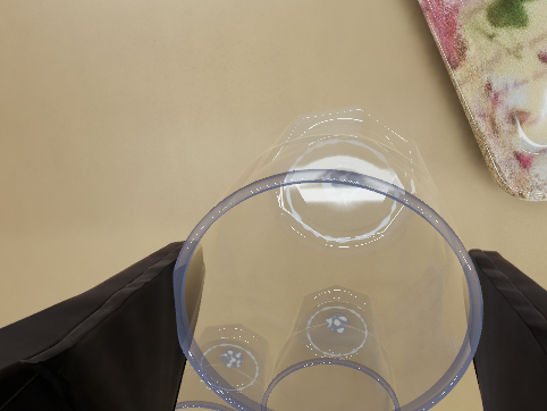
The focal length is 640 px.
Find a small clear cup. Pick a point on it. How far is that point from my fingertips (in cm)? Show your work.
Where the fingertips would meet: pixel (328, 236), depth ≈ 14.1 cm
Small clear cup: pixel (384, 308), depth ≈ 16.8 cm
Ahead = object depth − fingertip depth = 16.8 − 14.1 = 2.7 cm
Right of the fingertips ≈ 1.4 cm
Down from the fingertips ≈ 2.2 cm
Total distance = √(ahead² + right² + down²) = √(2.7² + 1.4² + 2.2²) = 3.8 cm
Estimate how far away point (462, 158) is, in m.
0.314
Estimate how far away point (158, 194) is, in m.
0.329
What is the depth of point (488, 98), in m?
0.293
